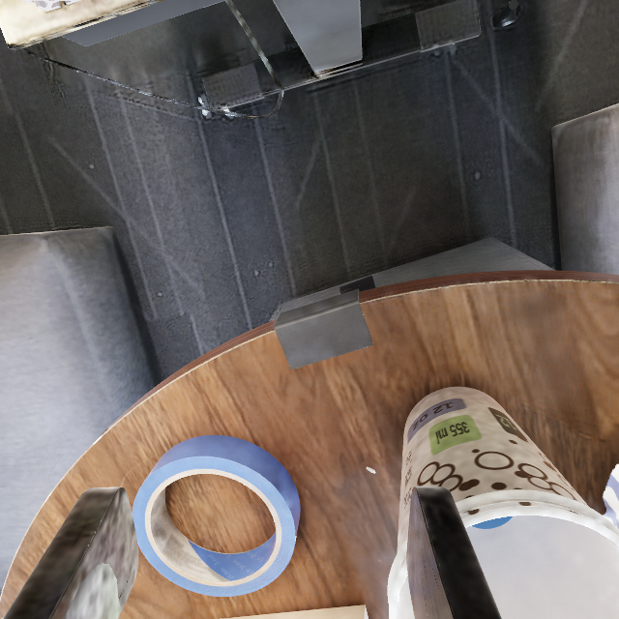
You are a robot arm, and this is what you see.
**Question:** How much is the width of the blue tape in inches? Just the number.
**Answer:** 3.8

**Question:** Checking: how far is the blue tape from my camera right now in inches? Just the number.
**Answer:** 12.2

